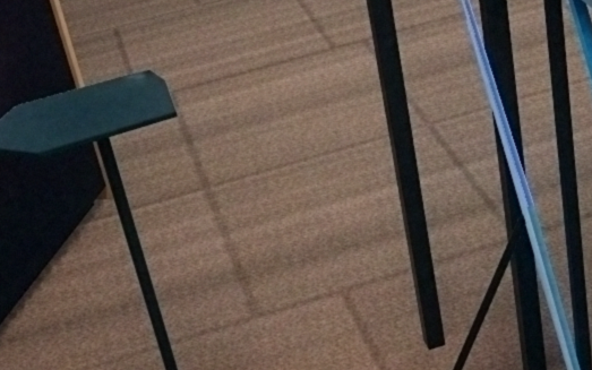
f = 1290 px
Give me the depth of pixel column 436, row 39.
10.3 feet.
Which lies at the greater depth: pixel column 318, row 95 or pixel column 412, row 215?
Pixel column 318, row 95.
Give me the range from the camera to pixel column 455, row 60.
10.0 feet.
